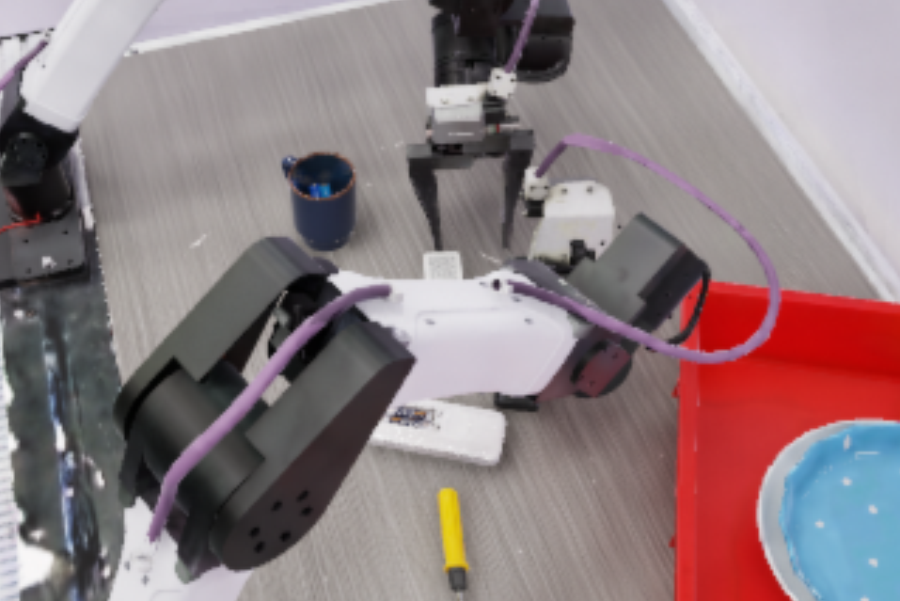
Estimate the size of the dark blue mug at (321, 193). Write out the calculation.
True span: about 9.5 cm
Edges: (316, 152), (328, 250)
Span in the image = sqrt((328 - 316)^2 + (250 - 152)^2) = 99 px
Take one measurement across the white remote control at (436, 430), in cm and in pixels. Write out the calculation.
True span: about 4.8 cm
Edges: (433, 453), (442, 400)
Span in the image = sqrt((442 - 433)^2 + (453 - 400)^2) = 54 px
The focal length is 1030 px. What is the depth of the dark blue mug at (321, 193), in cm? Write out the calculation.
Distance from the camera = focal length * true span / span in the image = 1030 * 9.5 / 99 = 98.8 cm
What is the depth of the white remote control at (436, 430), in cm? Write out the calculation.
Distance from the camera = focal length * true span / span in the image = 1030 * 4.8 / 54 = 91.6 cm
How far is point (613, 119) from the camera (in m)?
1.114
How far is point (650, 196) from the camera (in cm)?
104.7
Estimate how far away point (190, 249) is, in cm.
103.7
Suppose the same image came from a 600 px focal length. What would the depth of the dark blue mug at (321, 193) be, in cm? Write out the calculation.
Distance from the camera = focal length * true span / span in the image = 600 * 9.5 / 99 = 57.6 cm
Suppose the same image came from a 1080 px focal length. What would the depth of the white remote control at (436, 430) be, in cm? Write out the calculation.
Distance from the camera = focal length * true span / span in the image = 1080 * 4.8 / 54 = 96.0 cm
